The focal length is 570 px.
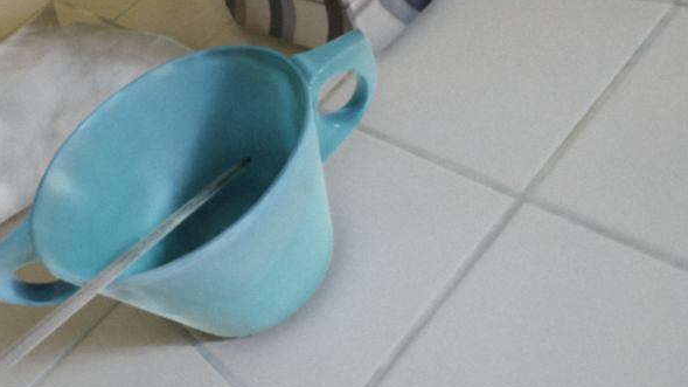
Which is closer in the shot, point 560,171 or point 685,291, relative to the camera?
point 685,291

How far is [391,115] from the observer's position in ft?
0.826

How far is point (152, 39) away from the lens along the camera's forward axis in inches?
13.09

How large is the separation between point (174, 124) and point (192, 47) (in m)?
0.146

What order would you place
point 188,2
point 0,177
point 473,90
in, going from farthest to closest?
point 188,2 → point 0,177 → point 473,90

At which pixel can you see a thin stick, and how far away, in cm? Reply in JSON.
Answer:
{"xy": [32, 337], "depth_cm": 11.9}

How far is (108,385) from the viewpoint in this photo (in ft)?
0.693

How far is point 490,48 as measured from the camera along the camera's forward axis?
25.8 centimetres

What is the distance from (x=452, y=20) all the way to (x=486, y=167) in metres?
0.097

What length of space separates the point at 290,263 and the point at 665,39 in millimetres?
171

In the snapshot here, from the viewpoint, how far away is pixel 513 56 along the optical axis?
9.81 inches

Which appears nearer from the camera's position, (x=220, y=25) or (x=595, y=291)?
(x=595, y=291)

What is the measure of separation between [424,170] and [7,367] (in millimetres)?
157

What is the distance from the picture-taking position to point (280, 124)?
0.696 ft

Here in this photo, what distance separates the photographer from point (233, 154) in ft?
0.760

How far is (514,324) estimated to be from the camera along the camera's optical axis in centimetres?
17.5

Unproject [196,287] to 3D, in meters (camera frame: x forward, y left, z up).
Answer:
(0.157, 0.040, -0.026)

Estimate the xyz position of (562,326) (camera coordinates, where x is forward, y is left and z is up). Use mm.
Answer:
(170, -64, -39)
